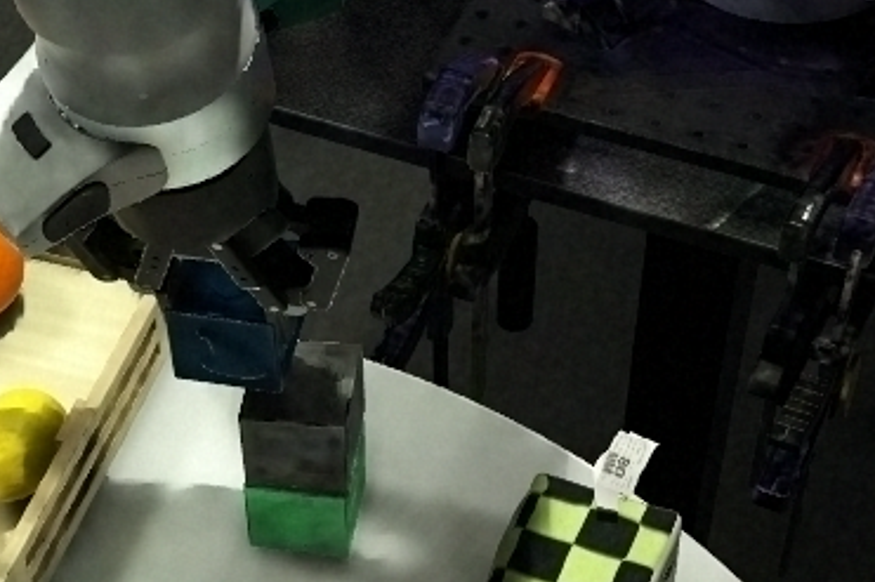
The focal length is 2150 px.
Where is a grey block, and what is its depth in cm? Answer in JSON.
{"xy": [307, 427], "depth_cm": 106.9}
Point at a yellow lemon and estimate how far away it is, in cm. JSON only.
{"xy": [12, 444], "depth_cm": 114.5}
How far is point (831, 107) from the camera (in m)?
1.229
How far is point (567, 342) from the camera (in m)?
2.192
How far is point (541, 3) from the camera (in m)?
1.312
